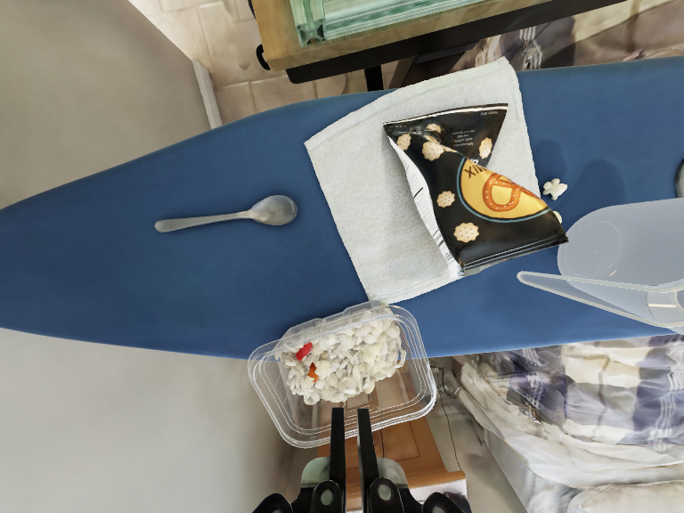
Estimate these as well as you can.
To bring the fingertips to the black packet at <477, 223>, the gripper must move 10.4 cm to the right, 12.4 cm up and 4.7 cm forward.
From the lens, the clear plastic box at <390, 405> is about 23.0 cm away.
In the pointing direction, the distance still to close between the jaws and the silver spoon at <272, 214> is 12.7 cm.
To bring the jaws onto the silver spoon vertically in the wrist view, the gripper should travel 14.5 cm up.
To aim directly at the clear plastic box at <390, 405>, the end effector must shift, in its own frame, down.
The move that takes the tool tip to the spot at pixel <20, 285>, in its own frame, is 42.1 cm to the left, 5.5 cm up and 14.0 cm forward.
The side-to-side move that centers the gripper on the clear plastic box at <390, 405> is 5.1 cm to the right.
